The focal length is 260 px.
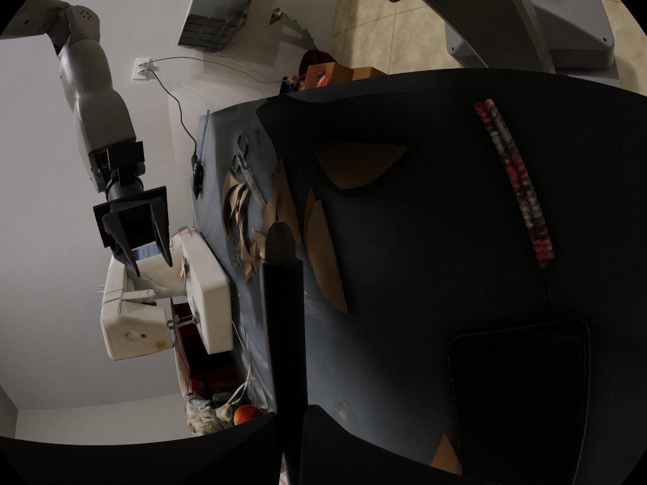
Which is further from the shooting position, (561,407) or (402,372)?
(402,372)

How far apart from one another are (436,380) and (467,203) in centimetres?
11.2

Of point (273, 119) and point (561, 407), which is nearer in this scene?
point (561, 407)

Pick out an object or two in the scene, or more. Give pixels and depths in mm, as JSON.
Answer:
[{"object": "white sewing machine", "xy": [126, 330], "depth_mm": 357}, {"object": "metal scissors", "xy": [257, 199], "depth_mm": 331}, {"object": "dark pencil", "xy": [276, 302], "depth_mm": 49}]

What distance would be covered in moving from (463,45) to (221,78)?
1.237m

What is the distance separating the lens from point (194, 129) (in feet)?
4.044

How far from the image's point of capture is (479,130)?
0.113 m

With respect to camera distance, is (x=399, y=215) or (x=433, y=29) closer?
(x=399, y=215)

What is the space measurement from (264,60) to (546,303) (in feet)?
5.541

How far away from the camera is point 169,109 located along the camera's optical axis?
1.106m

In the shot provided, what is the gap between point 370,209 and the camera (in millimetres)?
183

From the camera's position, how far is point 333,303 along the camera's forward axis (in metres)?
0.216

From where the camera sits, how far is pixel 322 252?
0.225 metres

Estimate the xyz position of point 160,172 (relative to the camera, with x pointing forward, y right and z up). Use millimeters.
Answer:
(1207, -882, 377)

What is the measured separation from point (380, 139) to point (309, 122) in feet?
0.312

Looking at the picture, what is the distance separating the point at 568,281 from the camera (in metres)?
0.083

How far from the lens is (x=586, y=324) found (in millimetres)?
71

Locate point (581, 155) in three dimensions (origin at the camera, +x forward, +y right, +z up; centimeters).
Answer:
(7.2, 11.4, 3.9)
